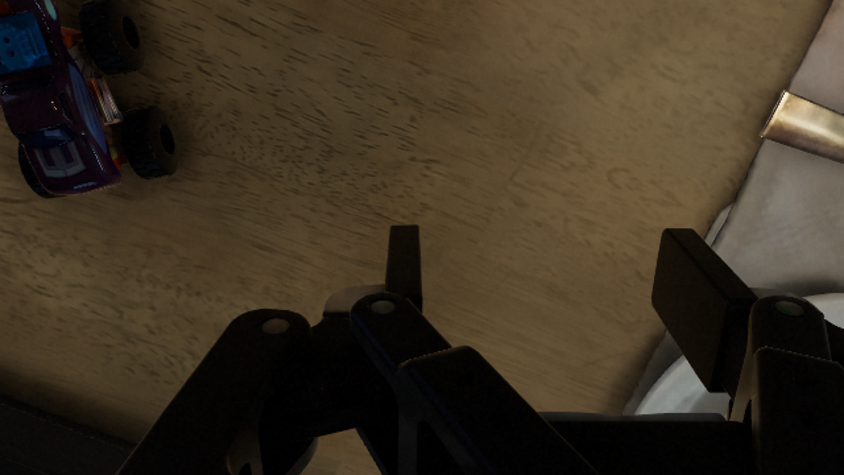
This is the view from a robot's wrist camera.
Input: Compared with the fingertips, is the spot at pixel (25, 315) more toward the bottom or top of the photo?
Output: Bottom.
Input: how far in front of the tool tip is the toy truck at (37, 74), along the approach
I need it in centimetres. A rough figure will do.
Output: Approx. 8 centimetres.
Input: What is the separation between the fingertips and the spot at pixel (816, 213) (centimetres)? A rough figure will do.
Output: Approx. 18 centimetres.
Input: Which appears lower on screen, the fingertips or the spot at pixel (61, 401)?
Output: The spot at pixel (61, 401).
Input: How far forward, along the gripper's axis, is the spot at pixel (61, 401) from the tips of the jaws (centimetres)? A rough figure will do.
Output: Approx. 11 centimetres.
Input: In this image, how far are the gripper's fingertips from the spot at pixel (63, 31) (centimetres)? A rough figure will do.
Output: Approx. 18 centimetres.
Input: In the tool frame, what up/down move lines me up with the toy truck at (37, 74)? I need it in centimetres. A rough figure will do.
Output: 3 centimetres up.
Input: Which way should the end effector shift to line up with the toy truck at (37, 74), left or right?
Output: Left.
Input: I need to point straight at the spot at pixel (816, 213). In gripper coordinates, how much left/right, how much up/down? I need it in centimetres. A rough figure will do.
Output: 14 centimetres right, 4 centimetres down.
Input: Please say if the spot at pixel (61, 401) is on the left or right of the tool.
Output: Left.
